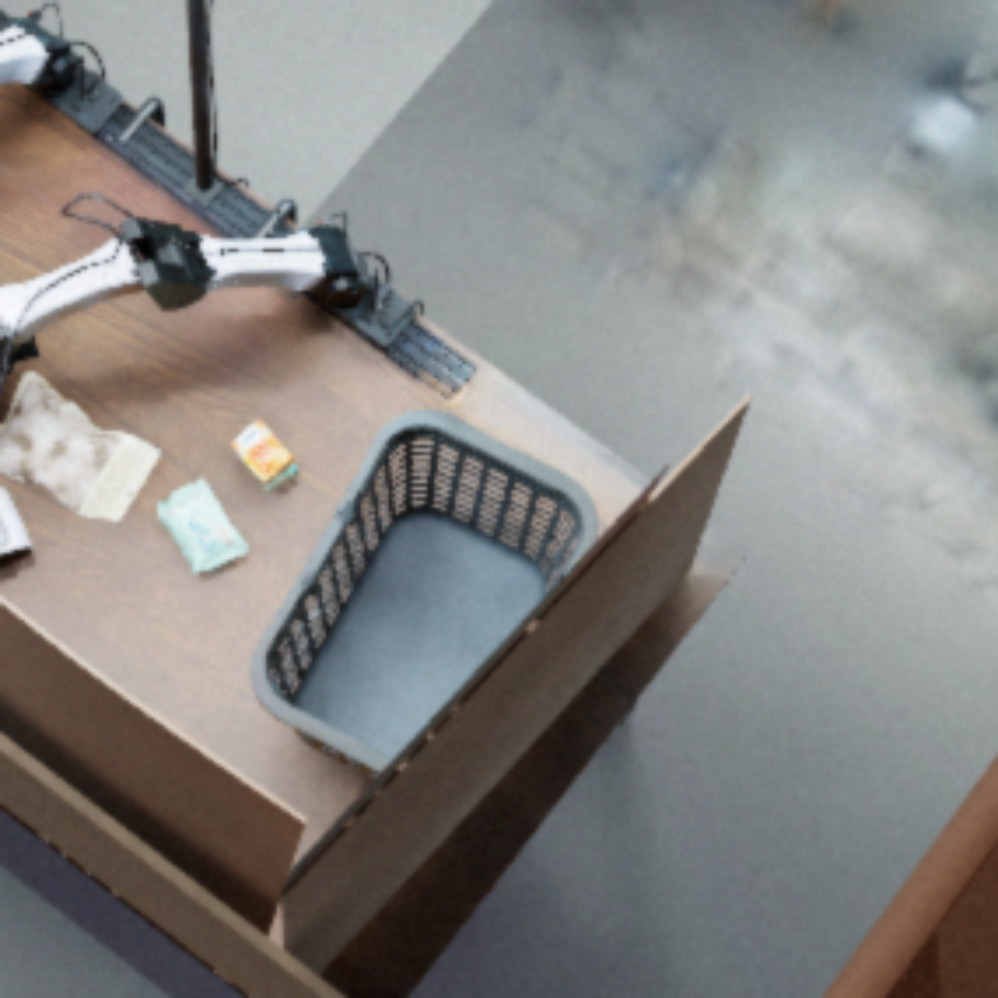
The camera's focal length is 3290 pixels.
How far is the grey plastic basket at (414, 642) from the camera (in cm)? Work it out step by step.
True size: about 45.2 cm
Opposite edges: (333, 756), (510, 444)
Size in the image = sqrt((510 - 333)^2 + (756 - 444)^2) = 359 px
Distance = focal length * true size / size in the image = 3290 * 45.2 / 359 = 414.2 cm
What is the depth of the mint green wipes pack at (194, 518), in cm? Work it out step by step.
True size: about 11.6 cm
Opposite edges: (177, 490), (222, 563)
Size in the image = sqrt((222 - 177)^2 + (563 - 490)^2) = 86 px
Distance = focal length * true size / size in the image = 3290 * 11.6 / 86 = 443.8 cm
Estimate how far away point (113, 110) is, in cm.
445.8
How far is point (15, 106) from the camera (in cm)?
449.8
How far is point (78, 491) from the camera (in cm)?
431.0
